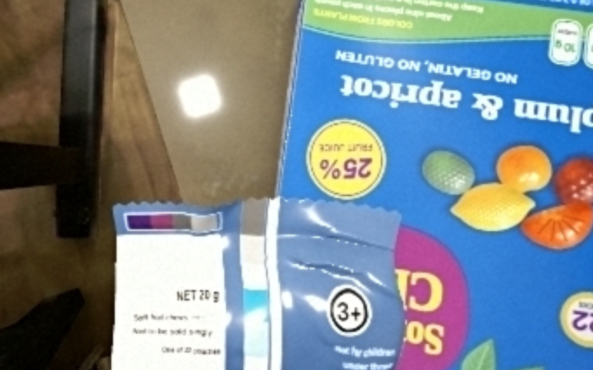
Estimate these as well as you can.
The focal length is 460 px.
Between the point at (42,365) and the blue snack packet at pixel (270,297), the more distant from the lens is the point at (42,365).
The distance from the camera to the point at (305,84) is 8.4 inches.
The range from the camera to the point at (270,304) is 4.3 inches.
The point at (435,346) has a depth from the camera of 8.9 inches.
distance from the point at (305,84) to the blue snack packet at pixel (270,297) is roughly 5.0 inches
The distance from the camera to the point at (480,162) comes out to 9.0 inches.
